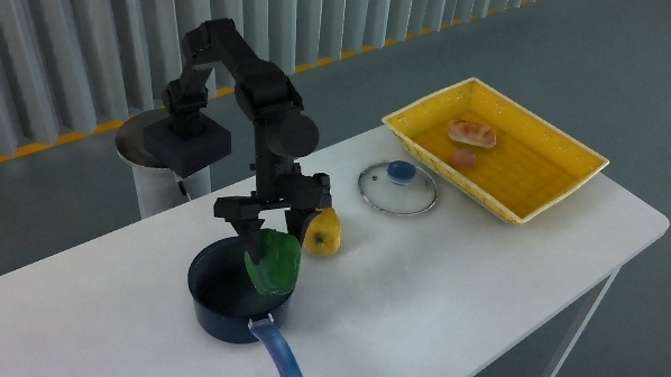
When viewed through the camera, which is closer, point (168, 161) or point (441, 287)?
point (441, 287)

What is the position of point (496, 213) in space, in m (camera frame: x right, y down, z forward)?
(0.336, 0.053, 1.279)

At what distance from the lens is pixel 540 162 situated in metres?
1.419

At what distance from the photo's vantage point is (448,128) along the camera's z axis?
4.692ft

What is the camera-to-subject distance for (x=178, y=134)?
1401 mm

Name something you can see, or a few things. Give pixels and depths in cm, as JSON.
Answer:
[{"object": "dark blue pot", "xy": [246, 322], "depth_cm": 95.7}, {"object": "green bell pepper", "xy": [269, 270], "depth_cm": 89.8}, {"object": "clear glass lid", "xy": [419, 192], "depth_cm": 128.6}, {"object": "yellow basket", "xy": [514, 178], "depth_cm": 136.4}, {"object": "golden brown bread", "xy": [472, 130], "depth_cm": 141.4}]

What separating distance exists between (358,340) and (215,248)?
285 millimetres

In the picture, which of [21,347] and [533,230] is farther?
[533,230]

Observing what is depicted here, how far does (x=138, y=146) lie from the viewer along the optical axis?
147.3 cm

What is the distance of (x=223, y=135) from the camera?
1.431 m

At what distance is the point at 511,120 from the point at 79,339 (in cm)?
105.0

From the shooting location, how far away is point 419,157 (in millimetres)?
1395

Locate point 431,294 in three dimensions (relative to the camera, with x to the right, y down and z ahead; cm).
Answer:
(17.4, 19.2, 111.4)

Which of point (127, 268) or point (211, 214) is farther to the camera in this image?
point (211, 214)

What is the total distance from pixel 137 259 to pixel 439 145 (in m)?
0.711

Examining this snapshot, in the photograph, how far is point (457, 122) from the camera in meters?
1.429

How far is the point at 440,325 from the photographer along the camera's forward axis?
106.3 centimetres

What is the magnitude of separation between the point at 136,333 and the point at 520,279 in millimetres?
690
